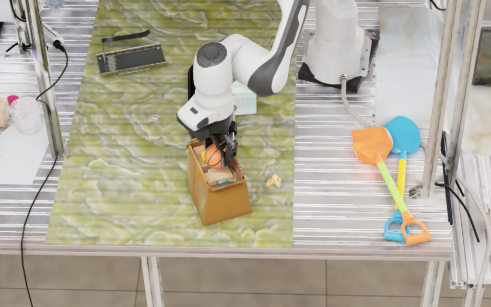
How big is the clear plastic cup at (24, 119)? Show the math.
Actual size ≈ 10.1 cm
Edges: (24, 96), (25, 134)
Size in the image = √((25 - 24)² + (134 - 96)²) = 38 px
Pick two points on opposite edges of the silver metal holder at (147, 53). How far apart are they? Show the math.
Actual size ≈ 18.6 cm
Edges: (97, 59), (161, 47)
Size in the image = √((161 - 97)² + (59 - 47)²) = 65 px
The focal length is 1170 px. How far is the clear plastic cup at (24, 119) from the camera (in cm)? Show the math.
Distance = focal length × actual size / size in the image = 1170 × 10.1 / 38 = 311.0 cm
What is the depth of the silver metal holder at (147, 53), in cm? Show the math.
Distance = focal length × actual size / size in the image = 1170 × 18.6 / 65 = 334.8 cm
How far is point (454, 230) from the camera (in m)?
3.029
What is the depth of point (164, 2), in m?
3.509
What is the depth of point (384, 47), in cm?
333.0
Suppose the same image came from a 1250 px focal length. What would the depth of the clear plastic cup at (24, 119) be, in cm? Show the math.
Distance = focal length × actual size / size in the image = 1250 × 10.1 / 38 = 332.2 cm
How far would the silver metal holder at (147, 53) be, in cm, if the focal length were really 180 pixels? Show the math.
Distance = focal length × actual size / size in the image = 180 × 18.6 / 65 = 51.5 cm
